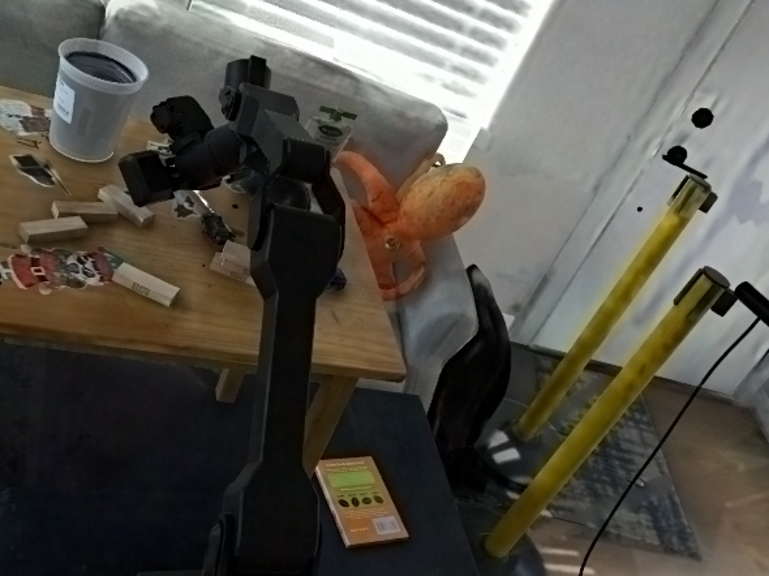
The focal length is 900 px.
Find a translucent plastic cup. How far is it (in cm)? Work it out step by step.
Position in the image: (80, 127)
Edge pixels: (92, 161), (105, 41)
Apparent size = √((105 − 92)² + (161 − 41)²) = 121 px
True size ≈ 16.9 cm
Depth = focal length × true size / apparent size = 900 × 16.9 / 121 = 125.7 cm
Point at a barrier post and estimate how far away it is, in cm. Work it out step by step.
Position in the image: (508, 455)
Edge pixels: (493, 476), (704, 179)
Apparent size = √((704 − 493)² + (476 − 179)²) = 364 px
True size ≈ 100.5 cm
Depth = focal length × true size / apparent size = 900 × 100.5 / 364 = 248.5 cm
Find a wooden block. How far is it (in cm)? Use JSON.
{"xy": [43, 227], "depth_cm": 109.1}
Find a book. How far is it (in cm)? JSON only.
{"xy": [355, 489], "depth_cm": 172.2}
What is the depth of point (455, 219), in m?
2.117
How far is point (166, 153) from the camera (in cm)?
134.5
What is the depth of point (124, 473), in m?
1.530
